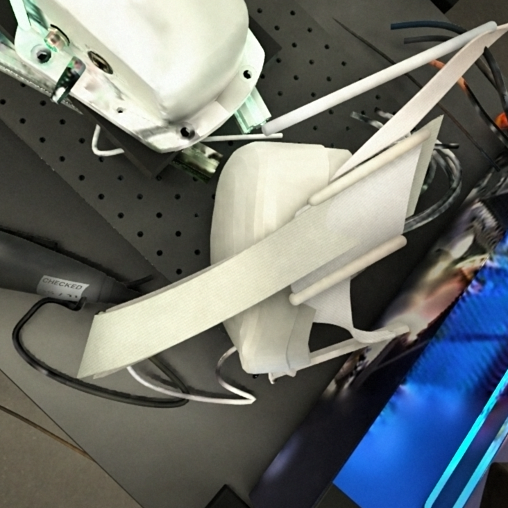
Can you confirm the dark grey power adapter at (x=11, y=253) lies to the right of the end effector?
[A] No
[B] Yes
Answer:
A
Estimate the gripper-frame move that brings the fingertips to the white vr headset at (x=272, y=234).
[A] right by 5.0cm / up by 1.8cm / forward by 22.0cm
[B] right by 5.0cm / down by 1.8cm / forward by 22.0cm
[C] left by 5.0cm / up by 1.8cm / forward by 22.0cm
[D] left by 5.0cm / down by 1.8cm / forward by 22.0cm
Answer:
B
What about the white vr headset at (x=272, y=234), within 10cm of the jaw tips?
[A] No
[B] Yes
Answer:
A
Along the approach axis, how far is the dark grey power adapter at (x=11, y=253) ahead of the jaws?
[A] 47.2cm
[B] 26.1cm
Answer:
B
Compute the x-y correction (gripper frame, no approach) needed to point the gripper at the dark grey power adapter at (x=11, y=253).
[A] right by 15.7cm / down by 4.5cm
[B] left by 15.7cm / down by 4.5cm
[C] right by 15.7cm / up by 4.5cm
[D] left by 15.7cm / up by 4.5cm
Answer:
B
